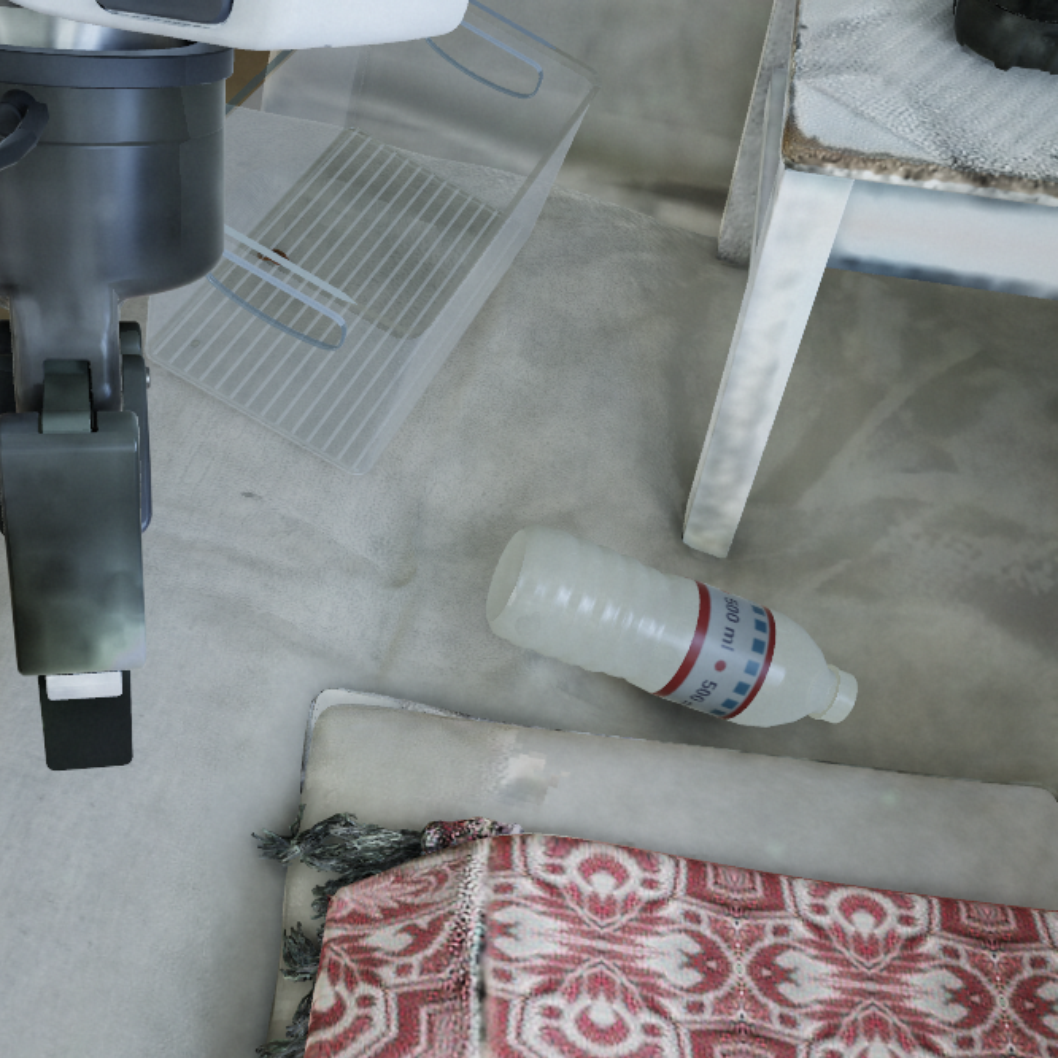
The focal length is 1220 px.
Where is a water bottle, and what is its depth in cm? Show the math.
Pixel: (590, 591)
Edge pixels: (495, 571), (833, 693)
Apparent span = sqrt((833 - 495)^2 + (693 - 571)^2) = 359 px
Actual span ≈ 19.1 cm
Depth = focal length * actual span / apparent span = 1220 * 19.1 / 359 = 64.9 cm
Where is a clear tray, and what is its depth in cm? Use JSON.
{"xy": [350, 239], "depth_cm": 76.2}
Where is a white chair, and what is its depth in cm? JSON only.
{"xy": [823, 170], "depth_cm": 49.8}
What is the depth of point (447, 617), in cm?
65.2
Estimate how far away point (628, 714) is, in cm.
66.4
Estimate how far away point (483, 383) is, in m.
0.744
